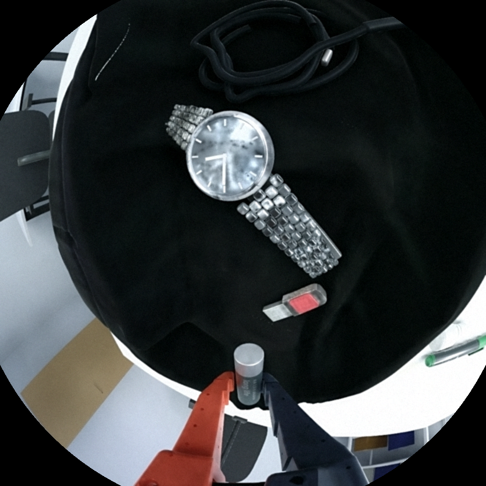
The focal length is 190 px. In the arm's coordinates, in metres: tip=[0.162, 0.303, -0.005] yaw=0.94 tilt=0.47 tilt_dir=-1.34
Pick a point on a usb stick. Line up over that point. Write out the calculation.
Usb stick: pixel (309, 301)
Going straight down, the gripper lands at: (254, 321)
Error right in the image ≈ 0.033 m
Error up in the image ≈ 0.035 m
Image right, in the arm's axes = (cos(yaw), sin(yaw)) = (cos(0.94), sin(0.94)) = (0.590, 0.808)
Image up, in the arm's axes = (-sin(yaw), cos(yaw)) = (-0.808, 0.590)
Move = error right · image right + error up · image up = 0.033 · (0.590, 0.808) + 0.035 · (-0.808, 0.590) = (-0.009, 0.047) m
New position = tip + move = (0.162, 0.303) + (-0.009, 0.047) = (0.153, 0.350) m
Length of the move = √((-0.009)² + 0.047²) = 0.048 m
Lined up before the move (within 0.02 m)? 0.048 ≥ 0.02, so no
